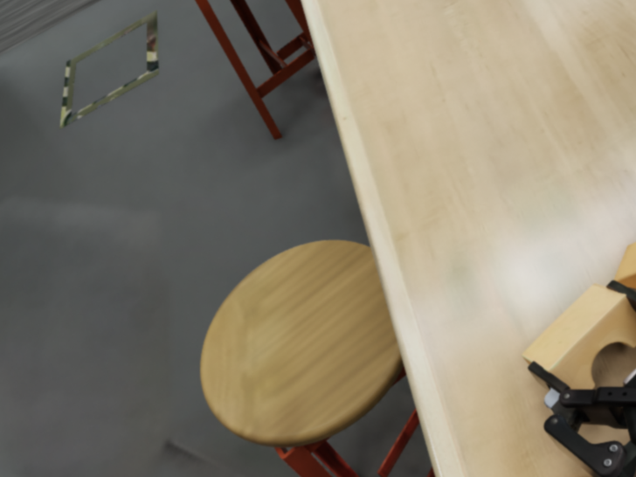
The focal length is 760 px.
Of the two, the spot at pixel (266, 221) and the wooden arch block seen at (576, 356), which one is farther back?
The spot at pixel (266, 221).
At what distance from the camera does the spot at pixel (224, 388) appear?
3.5 feet.
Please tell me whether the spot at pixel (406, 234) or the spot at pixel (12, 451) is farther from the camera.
The spot at pixel (12, 451).
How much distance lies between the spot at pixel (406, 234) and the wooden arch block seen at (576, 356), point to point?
0.8 feet.
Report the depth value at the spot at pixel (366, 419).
5.6 feet.
